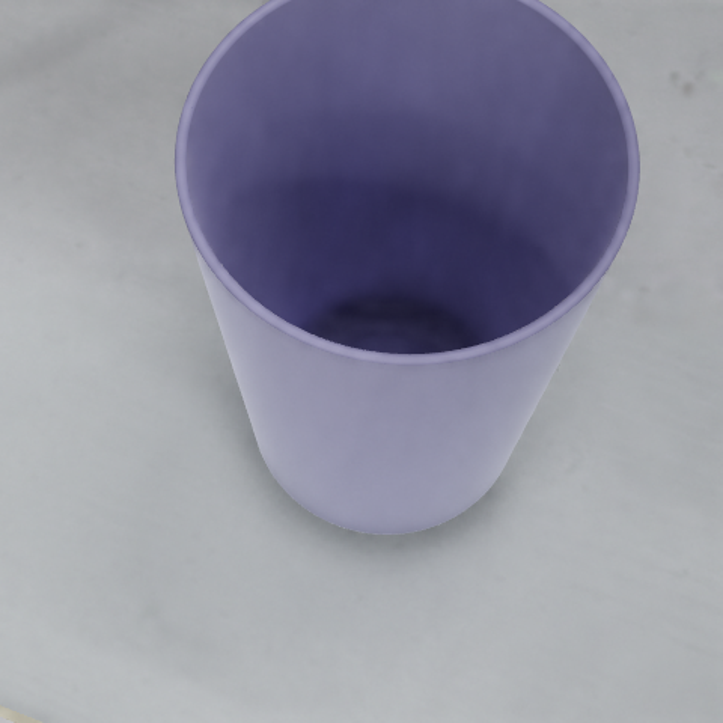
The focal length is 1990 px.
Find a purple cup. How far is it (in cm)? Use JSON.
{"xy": [312, 166], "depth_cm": 43.1}
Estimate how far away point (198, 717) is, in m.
0.45
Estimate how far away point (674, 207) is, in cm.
50.1
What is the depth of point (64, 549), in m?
0.47
